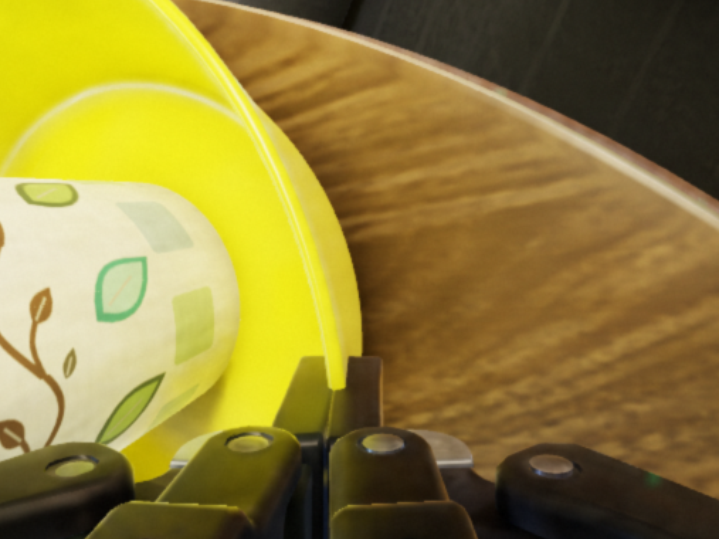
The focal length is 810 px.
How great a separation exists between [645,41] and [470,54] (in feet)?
0.85

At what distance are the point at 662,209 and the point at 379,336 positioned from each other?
0.07 metres

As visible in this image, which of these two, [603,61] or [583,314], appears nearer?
[583,314]

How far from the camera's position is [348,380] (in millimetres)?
123

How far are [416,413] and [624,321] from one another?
0.176ft

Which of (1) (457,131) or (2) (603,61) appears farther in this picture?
(2) (603,61)

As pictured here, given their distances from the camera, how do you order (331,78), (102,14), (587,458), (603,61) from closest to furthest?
1. (587,458)
2. (102,14)
3. (331,78)
4. (603,61)

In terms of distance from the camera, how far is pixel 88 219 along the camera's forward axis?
6.49 inches

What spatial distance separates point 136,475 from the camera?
8.89 inches

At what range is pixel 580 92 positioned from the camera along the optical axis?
45.55 inches

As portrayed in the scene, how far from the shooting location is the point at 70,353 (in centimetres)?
14.6

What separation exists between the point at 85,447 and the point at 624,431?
0.379 ft

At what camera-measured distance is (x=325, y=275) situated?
12.1 centimetres

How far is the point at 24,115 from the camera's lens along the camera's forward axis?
21.4cm

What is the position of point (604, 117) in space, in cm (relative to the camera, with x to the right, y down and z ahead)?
(35.6, -22.1, 114.8)

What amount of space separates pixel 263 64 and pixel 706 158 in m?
1.04

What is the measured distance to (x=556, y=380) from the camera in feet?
0.57

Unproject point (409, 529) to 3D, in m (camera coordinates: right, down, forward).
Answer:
(0.004, 0.021, 0.066)

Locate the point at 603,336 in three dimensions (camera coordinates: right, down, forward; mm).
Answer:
(51, 14, 168)

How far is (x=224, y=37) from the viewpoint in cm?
19.7

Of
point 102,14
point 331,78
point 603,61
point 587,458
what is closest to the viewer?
point 587,458

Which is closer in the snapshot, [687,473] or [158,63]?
[687,473]

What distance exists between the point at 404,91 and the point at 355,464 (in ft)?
0.36
